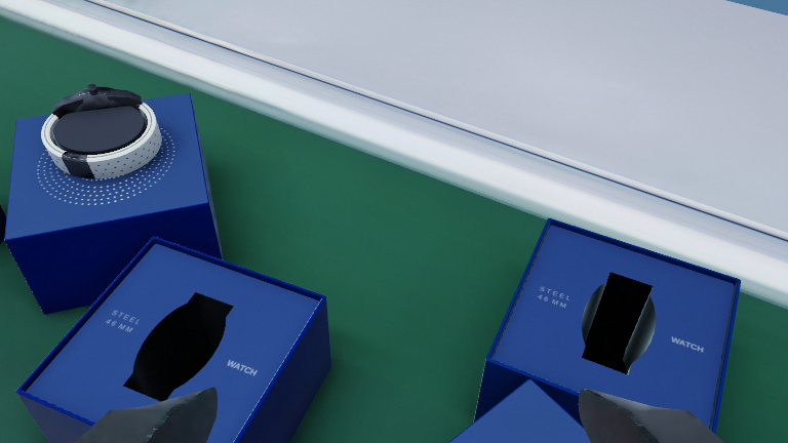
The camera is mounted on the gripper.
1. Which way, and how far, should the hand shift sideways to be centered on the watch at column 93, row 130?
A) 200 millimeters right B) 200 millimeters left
B
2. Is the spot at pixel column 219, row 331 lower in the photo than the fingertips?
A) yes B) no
B
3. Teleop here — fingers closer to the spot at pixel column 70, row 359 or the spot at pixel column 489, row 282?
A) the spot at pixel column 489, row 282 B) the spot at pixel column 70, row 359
B
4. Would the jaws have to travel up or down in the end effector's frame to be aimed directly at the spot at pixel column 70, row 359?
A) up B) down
B
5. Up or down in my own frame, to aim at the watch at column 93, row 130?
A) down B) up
B
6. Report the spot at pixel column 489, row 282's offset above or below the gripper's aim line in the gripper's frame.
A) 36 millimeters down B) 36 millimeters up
A
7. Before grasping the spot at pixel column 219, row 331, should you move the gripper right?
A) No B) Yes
A
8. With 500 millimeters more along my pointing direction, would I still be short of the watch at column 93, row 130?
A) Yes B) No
B
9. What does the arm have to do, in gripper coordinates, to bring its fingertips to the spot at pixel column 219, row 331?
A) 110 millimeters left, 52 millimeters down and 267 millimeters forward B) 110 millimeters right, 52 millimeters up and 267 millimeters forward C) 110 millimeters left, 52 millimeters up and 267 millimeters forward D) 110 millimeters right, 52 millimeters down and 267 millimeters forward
A
